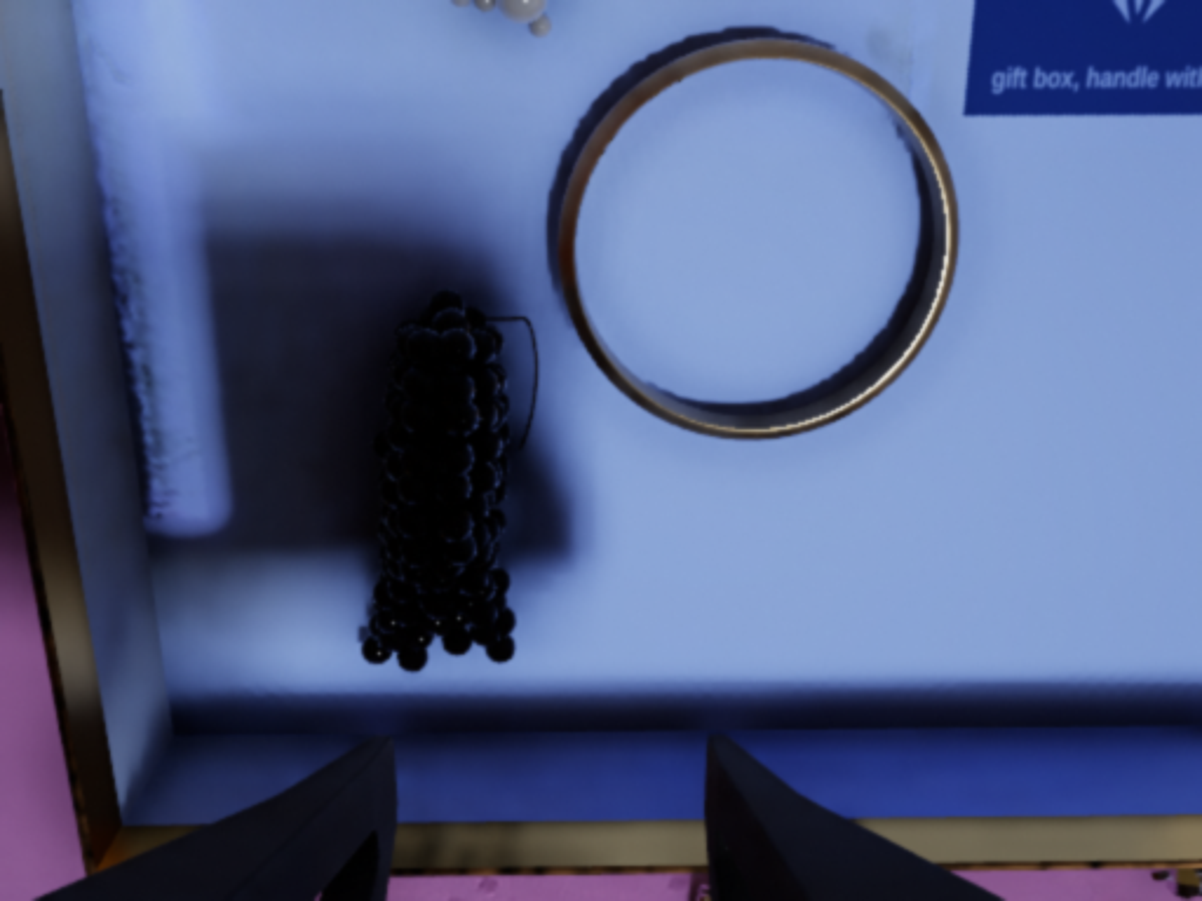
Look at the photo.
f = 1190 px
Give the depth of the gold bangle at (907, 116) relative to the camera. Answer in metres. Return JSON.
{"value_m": 0.185}
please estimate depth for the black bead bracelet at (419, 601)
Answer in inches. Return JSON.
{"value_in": 8.5}
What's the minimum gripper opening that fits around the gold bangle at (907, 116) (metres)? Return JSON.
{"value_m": 0.065}
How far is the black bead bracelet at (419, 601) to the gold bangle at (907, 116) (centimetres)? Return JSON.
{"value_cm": 11.7}
